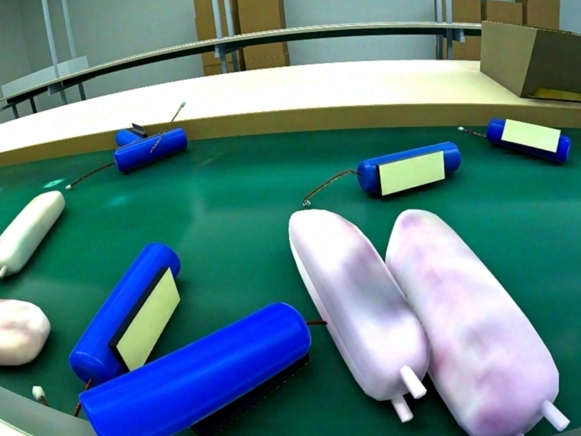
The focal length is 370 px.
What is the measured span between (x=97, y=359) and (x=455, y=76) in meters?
0.47

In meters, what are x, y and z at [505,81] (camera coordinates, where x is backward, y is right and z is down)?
(-0.336, 0.237, -0.151)

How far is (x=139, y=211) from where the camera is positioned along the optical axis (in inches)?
8.96

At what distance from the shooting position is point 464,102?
11.56 inches

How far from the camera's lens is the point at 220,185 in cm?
24.5

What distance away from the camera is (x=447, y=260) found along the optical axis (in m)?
0.10

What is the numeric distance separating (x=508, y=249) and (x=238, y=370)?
0.13 m

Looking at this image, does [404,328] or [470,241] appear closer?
[404,328]

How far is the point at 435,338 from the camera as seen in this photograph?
92 mm

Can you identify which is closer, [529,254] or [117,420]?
[117,420]

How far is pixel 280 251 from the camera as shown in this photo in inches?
6.79

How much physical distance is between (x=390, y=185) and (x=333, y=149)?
0.09m

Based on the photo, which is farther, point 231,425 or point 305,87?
point 305,87

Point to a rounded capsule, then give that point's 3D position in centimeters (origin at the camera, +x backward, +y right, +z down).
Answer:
[394,360], at (-8.7, 2.6, 3.7)

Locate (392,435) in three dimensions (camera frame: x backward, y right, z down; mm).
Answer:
(-88, 28, 62)

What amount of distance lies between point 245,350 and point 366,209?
0.12 meters

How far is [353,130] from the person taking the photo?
314 mm

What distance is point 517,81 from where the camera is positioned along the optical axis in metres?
0.30
